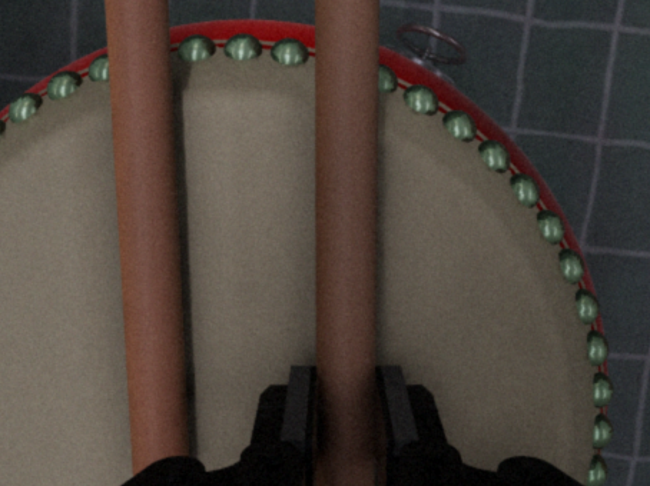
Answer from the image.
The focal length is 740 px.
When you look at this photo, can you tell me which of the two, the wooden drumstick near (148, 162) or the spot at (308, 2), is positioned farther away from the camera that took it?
the spot at (308, 2)
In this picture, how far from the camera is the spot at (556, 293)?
20.3 cm
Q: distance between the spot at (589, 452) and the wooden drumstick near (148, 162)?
14.8 cm
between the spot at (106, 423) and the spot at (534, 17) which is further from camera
the spot at (534, 17)
